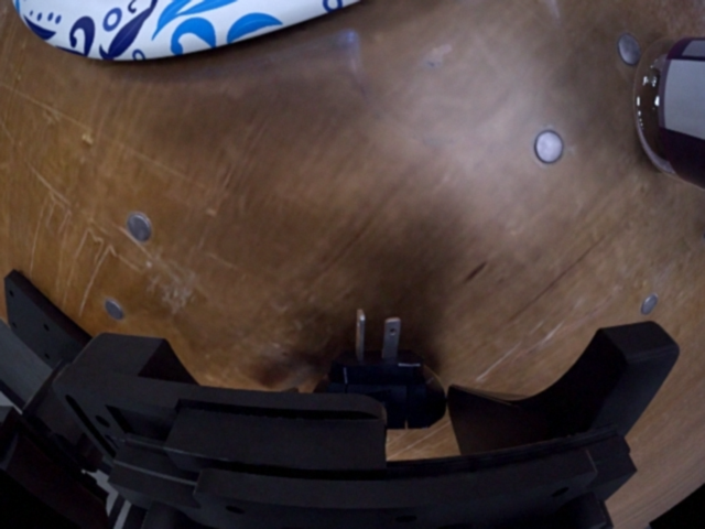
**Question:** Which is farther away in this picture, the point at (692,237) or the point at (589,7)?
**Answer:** the point at (692,237)

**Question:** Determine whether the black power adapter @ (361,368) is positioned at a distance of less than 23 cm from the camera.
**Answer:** yep

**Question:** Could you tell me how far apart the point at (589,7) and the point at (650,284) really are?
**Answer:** around 14.7 cm

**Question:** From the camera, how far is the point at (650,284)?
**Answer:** around 13.6 cm

